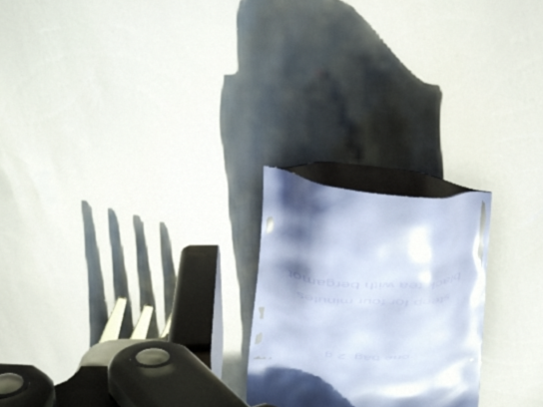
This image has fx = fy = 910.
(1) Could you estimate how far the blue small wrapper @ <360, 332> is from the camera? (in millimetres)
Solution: 209 mm
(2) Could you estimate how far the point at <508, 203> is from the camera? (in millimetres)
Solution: 211 mm
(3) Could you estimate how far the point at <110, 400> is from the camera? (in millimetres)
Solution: 120 mm
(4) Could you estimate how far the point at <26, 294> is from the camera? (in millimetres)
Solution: 219 mm
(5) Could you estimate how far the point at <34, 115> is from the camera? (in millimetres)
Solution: 203 mm
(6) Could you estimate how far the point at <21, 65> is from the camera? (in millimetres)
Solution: 199 mm
